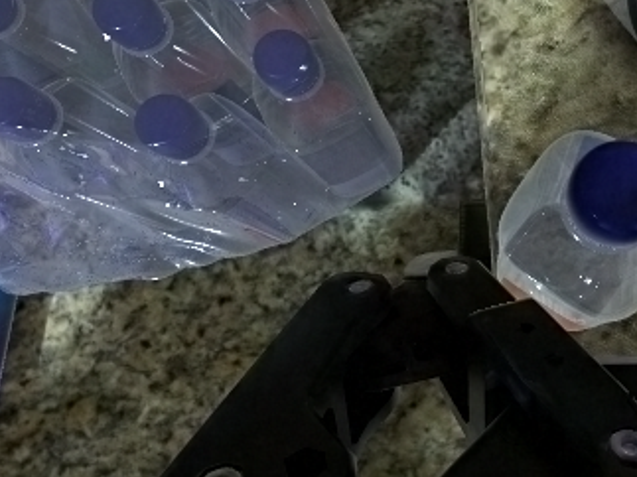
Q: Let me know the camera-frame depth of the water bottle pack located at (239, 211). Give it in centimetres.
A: 39 cm
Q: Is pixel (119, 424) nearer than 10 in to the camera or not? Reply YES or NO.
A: NO
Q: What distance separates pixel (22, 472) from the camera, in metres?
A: 0.53 m
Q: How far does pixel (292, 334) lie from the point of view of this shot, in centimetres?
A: 11 cm
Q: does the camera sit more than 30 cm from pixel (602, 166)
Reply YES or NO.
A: NO
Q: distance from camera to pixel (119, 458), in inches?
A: 20 in
